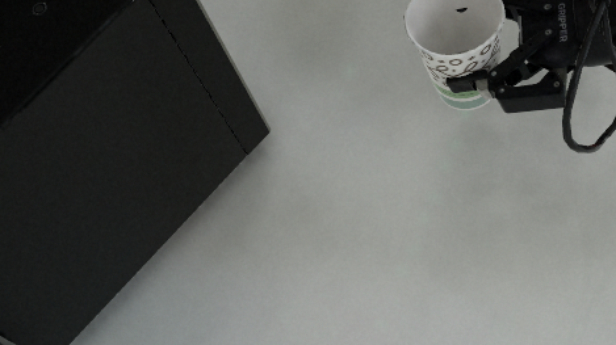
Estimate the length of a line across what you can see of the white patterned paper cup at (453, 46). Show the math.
Real span ≈ 8.1 cm
Edge pixels: (423, 62), (505, 19)
Span in pixels = √((505 − 423)² + (62 − 19)²) = 93 px
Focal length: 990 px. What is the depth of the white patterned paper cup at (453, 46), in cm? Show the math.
Depth = focal length × real span ÷ span in pixels = 990 × 8.1 ÷ 93 = 86.2 cm
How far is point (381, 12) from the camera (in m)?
1.055
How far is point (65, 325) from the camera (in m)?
0.908
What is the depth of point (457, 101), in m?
0.917
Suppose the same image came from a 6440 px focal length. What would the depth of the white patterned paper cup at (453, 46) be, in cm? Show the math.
Depth = focal length × real span ÷ span in pixels = 6440 × 8.1 ÷ 93 = 560.9 cm
